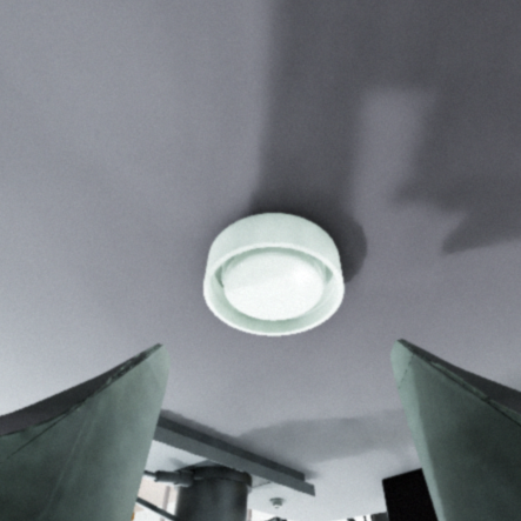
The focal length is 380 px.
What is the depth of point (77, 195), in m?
0.154
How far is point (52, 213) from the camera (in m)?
0.161
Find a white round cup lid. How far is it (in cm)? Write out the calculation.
Pixel: (262, 259)
Edge pixels: (206, 274), (342, 274)
Size in the image = 342 − 206 = 136 px
Real size ≈ 5.5 cm
Depth = focal length × real size / size in the image = 380 × 5.5 / 136 = 15.4 cm
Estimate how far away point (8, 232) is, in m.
0.168
